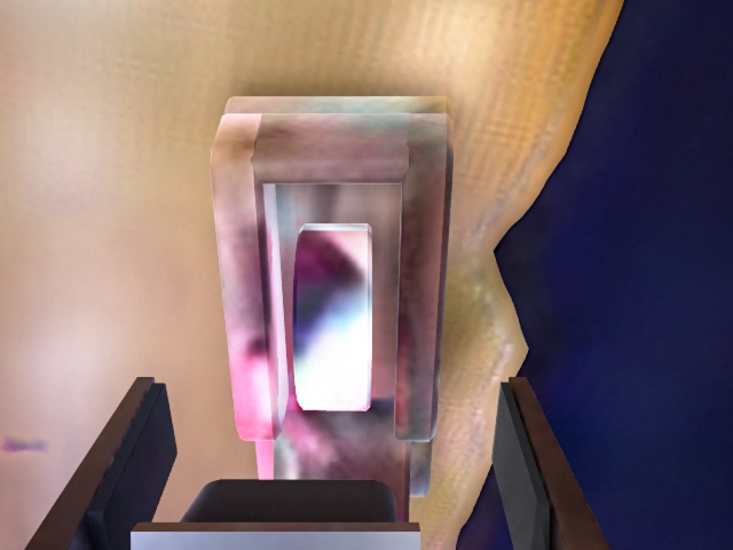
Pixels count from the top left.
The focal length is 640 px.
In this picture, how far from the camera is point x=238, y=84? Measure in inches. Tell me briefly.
It's roughly 7.4 inches from the lens.
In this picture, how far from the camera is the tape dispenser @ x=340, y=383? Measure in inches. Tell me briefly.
It's roughly 5.8 inches from the lens.
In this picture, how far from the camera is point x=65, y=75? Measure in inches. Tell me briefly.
It's roughly 7.3 inches from the lens.
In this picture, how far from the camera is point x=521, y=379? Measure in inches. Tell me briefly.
It's roughly 6.0 inches from the lens.
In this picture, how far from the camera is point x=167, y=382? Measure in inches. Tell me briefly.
It's roughly 9.3 inches from the lens.
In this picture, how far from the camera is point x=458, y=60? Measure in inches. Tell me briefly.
It's roughly 7.2 inches from the lens.
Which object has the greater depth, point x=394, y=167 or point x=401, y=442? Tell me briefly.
Point x=401, y=442 is farther.
